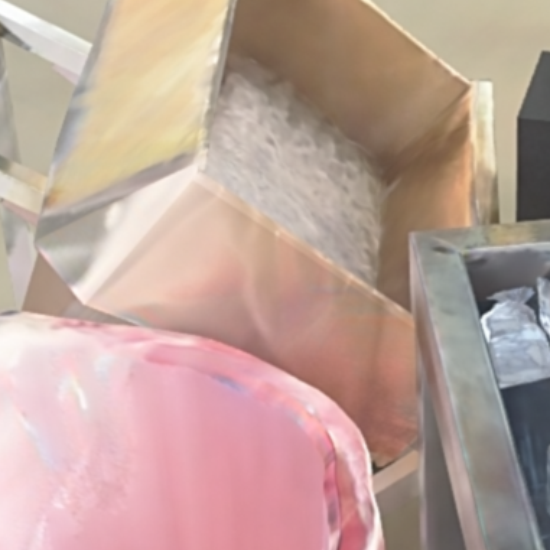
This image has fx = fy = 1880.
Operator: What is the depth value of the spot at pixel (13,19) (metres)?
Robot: Along the camera's viewing axis, the spot at pixel (13,19) is 2.16m out.
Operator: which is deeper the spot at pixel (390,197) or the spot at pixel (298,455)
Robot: Comparing how far the spot at pixel (390,197) and the spot at pixel (298,455) are from the camera, the farther is the spot at pixel (390,197).
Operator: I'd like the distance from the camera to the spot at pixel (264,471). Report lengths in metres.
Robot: The depth of the spot at pixel (264,471) is 1.61m.
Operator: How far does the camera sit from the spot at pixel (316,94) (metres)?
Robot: Measured from the camera, the spot at pixel (316,94) is 2.14m away.
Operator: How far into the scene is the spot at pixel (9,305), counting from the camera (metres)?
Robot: The camera sees the spot at pixel (9,305) at a depth of 2.85m.
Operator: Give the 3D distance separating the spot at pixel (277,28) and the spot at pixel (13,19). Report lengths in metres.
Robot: The distance separating the spot at pixel (277,28) and the spot at pixel (13,19) is roughly 0.31m.
